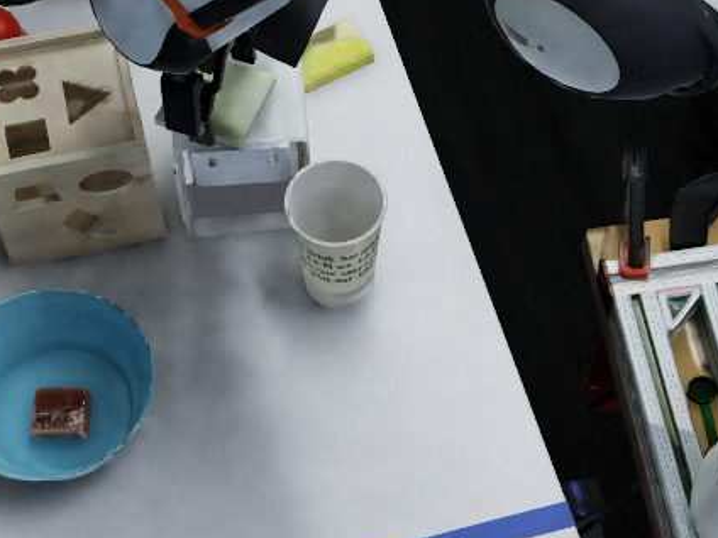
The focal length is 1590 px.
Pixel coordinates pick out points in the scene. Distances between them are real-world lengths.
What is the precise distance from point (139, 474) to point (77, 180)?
25.4cm

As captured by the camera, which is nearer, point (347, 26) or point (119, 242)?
point (119, 242)

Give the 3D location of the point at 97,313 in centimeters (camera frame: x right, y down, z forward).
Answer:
(-22.2, 3.8, 135.5)

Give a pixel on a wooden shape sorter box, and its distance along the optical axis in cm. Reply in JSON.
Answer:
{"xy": [88, 217], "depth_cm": 146.2}

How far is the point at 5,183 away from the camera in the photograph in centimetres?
133.3

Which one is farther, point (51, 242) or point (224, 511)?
point (51, 242)

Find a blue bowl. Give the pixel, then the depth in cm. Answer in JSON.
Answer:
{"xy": [63, 352], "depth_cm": 139.0}

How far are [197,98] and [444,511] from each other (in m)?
0.394

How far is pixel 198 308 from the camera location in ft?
4.646

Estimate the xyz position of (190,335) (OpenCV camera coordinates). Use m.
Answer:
(-0.148, 0.059, 1.402)

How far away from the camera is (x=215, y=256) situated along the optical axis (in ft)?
4.738

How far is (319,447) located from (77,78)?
0.382 metres

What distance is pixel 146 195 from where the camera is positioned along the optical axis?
1393mm

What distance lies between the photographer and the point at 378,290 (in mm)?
1423

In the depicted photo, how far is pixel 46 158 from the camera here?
1329mm

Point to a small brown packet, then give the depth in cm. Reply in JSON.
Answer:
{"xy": [58, 420], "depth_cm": 133.8}

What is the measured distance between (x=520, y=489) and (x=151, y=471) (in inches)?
12.19

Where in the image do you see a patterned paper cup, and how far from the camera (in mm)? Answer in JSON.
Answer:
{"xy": [334, 239], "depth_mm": 1433}

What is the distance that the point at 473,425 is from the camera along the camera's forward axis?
135.2 cm

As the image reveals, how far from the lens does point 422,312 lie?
4.627 ft
